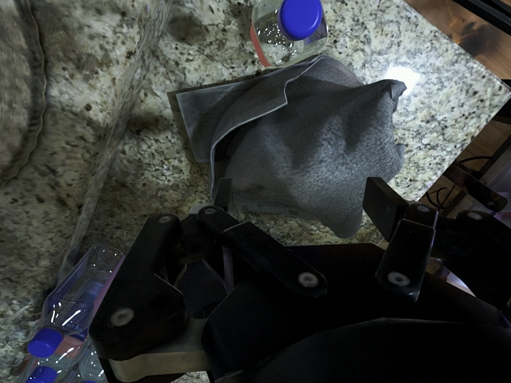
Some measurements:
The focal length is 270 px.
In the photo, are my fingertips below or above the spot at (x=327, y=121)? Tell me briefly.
The fingertips appear below the spot at (x=327, y=121) in the photo.
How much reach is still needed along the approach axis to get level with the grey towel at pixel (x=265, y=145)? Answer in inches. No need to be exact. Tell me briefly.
It's 4 inches.
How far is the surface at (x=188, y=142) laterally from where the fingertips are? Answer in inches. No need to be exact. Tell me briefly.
Looks like 5 inches left.
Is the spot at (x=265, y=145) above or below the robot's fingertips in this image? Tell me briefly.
The spot at (x=265, y=145) appears above the robot's fingertips in the image.
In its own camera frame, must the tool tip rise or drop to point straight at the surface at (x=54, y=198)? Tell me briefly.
In the picture, down.
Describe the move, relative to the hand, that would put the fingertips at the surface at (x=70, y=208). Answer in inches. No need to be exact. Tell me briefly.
Should be 10 inches left, 3 inches down and 5 inches forward.
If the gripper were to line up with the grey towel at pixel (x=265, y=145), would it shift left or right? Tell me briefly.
The answer is left.
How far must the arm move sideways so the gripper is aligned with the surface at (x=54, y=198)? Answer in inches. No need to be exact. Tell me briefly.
From here, 10 inches left.
